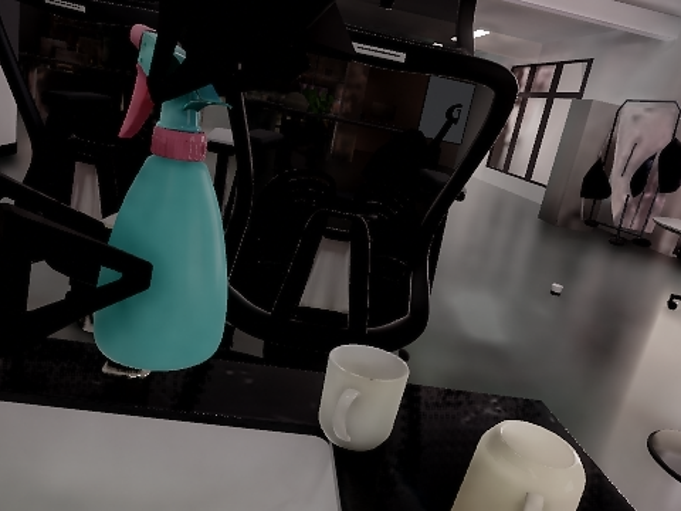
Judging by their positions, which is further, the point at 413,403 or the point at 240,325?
the point at 240,325

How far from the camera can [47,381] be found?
1.755ft

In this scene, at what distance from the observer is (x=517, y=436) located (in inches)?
16.35

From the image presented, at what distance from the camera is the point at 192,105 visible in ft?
1.030

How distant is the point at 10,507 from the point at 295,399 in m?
0.290

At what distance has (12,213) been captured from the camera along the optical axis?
230 mm

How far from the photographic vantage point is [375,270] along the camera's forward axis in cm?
116.1

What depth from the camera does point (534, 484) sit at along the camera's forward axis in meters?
0.376

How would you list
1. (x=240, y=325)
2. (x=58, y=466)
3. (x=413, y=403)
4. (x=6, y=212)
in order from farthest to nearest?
(x=240, y=325) → (x=413, y=403) → (x=58, y=466) → (x=6, y=212)

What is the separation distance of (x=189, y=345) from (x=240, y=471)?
0.274 m

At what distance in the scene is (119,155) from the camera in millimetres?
1378

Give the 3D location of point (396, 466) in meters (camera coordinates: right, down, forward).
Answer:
(0.053, 0.197, 0.511)

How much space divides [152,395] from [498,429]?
1.098ft

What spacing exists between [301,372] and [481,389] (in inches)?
56.23

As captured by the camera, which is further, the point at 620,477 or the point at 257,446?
the point at 620,477

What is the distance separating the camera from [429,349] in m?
2.182

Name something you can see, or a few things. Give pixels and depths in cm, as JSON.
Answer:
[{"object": "turquoise spray bottle", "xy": [186, 274], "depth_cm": 32.2}]

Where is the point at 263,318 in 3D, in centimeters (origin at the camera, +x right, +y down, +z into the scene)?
(-15.4, 12.6, 109.2)
